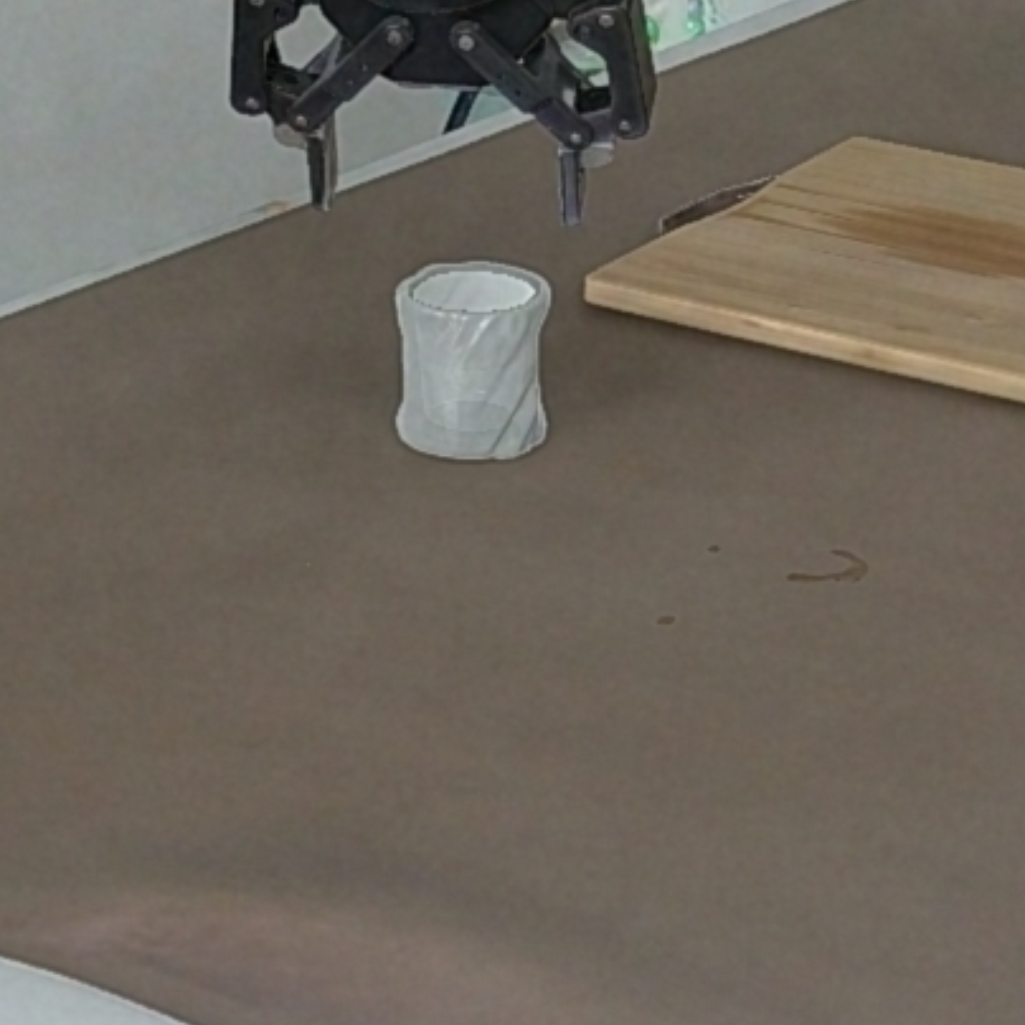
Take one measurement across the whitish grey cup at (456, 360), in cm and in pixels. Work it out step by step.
True size ≈ 5.0 cm
Edge pixels: (404, 360), (537, 360)
Size in pixels = 537 − 404 = 133 px
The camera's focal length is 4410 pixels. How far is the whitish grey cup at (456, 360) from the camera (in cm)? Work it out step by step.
Distance from the camera = focal length × true size / size in pixels = 4410 × 5.0 / 133 = 165.8 cm
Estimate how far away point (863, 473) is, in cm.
165.3
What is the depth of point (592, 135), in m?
1.578
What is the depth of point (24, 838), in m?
1.342
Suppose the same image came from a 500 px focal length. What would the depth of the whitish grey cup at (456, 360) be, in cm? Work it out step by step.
Distance from the camera = focal length × true size / size in pixels = 500 × 5.0 / 133 = 18.8 cm
